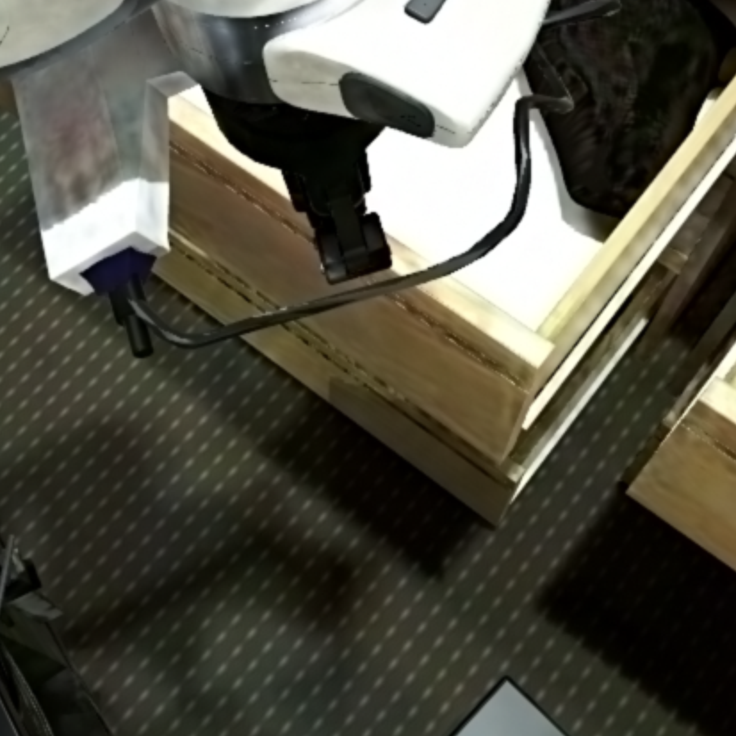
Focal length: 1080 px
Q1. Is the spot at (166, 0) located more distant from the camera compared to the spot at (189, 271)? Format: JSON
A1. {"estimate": false}

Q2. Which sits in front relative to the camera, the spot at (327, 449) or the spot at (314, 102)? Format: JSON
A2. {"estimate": "spot at (314, 102)"}

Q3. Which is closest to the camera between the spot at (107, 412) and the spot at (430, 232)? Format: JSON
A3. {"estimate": "spot at (430, 232)"}

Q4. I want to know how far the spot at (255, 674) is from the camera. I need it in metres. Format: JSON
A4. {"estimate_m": 1.29}

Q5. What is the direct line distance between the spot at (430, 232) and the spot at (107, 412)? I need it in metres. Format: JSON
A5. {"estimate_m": 0.69}

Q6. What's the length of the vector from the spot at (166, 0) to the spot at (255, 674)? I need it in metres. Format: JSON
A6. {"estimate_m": 1.08}

